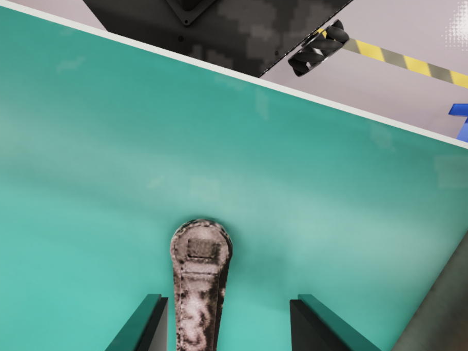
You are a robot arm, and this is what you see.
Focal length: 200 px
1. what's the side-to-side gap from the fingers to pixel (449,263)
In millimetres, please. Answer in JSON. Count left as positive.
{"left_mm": -74}
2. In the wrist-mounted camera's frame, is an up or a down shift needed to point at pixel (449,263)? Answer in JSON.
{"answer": "up"}
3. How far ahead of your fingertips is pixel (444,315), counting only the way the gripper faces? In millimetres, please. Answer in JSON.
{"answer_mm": 8}
